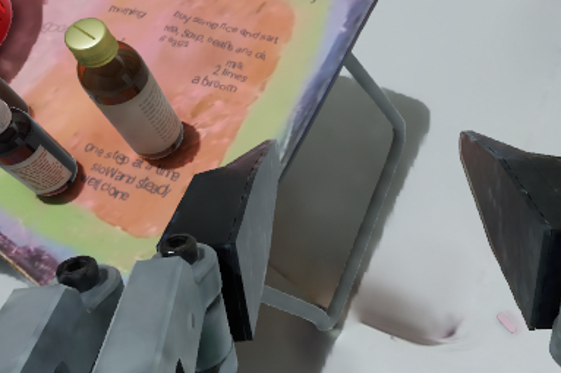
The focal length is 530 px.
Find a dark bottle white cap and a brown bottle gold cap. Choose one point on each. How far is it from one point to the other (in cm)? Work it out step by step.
Dark bottle white cap: pixel (31, 141), depth ≈ 40.4 cm
Brown bottle gold cap: pixel (125, 108), depth ≈ 39.7 cm
Gap in the image plane ≈ 7.8 cm
Depth gap = 40.4 − 39.7 = 0.7 cm
Distance = √(gap in the image plane² + depth gap²) = √(7.8² + 0.7²) = 7.8 cm
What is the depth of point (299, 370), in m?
0.638
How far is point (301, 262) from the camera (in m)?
0.699
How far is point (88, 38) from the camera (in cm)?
35.4
